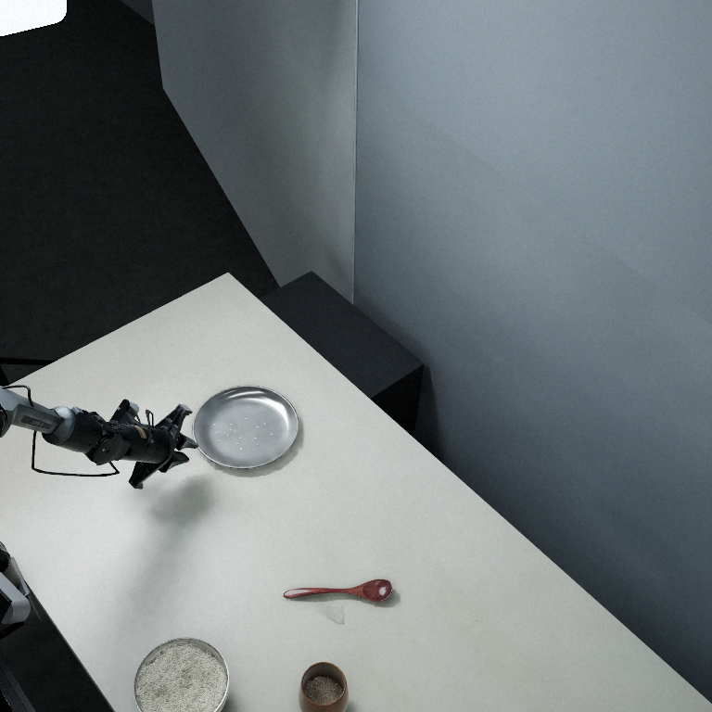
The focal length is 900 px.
1. Please tell me the depth of the reddish brown wooden spoon at (379, 590) as seen from the camera.
1: 1.48 m
2: 0.75 m
1
2. Which one's nearer, the silver metal plate at (236, 443) or point (517, 476)?
1: the silver metal plate at (236, 443)
2: point (517, 476)
1
3. Calculate the distance from the brown cup at (331, 690) to the reddish brown wooden spoon at (379, 590).
1: 0.71 m
2: 0.30 m
3: 0.20 m
4: 0.46 m
3
4. Give the depth of point (384, 11) relative to the camera.
1: 1.04 m
2: 1.68 m
2
5. I'd like to know the distance between point (517, 476) and the silver metal plate at (236, 443).
1: 0.69 m
2: 1.10 m
3: 1.74 m
1
6. In this picture, how far from the camera is point (249, 144)?
1: 6.01 m
2: 12.37 m
3: 2.92 m
4: 1.42 m
3
7. Guess how far the brown cup at (331, 690) is from the lens.
1: 0.65 m
2: 1.34 m
3: 2.76 m
4: 5.70 m
2
